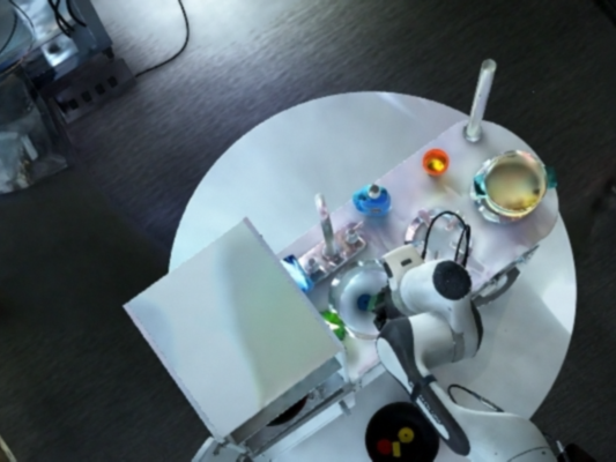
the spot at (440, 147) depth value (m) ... 2.19
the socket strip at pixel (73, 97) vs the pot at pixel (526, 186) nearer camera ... pot
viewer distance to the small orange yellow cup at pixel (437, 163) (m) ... 2.18
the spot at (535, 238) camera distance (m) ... 2.13
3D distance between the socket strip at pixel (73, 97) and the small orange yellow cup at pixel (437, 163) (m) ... 1.72
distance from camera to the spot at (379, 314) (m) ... 2.04
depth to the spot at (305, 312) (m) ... 1.73
